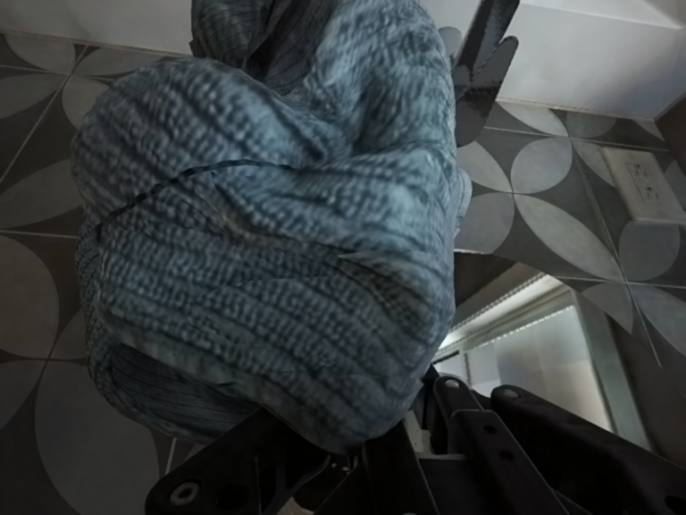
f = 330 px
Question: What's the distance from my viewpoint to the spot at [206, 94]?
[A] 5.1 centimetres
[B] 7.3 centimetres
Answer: B

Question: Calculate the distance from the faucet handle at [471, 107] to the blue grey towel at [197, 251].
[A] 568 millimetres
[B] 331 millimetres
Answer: B

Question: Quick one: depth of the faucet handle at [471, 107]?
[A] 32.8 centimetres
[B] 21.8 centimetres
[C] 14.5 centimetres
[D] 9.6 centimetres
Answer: A

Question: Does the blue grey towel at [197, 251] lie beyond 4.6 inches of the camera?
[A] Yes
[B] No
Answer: B

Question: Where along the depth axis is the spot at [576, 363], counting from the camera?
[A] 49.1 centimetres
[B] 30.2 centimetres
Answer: B

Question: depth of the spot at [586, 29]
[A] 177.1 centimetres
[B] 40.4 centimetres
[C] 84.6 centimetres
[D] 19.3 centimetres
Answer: B

